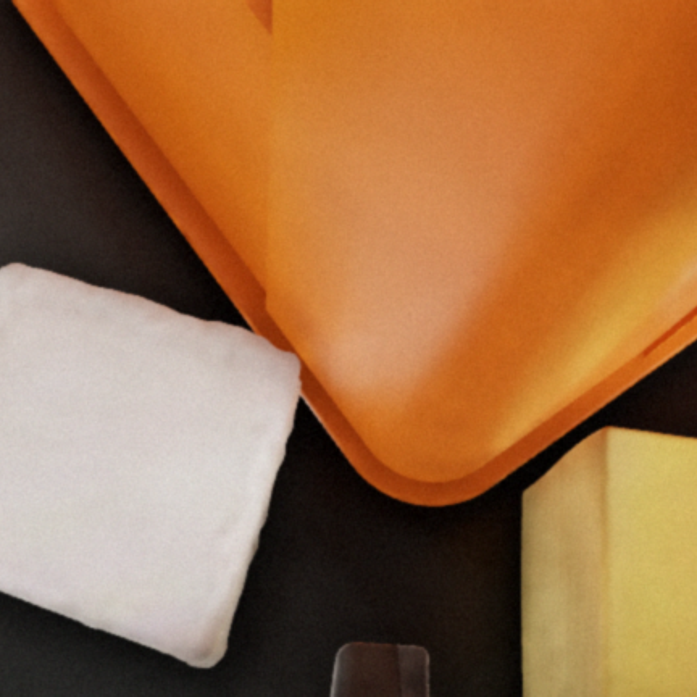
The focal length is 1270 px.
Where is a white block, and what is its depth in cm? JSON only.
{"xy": [147, 470], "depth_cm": 12.5}
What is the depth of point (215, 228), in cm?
14.9
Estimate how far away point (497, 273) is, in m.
0.08
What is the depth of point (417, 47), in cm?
6.5
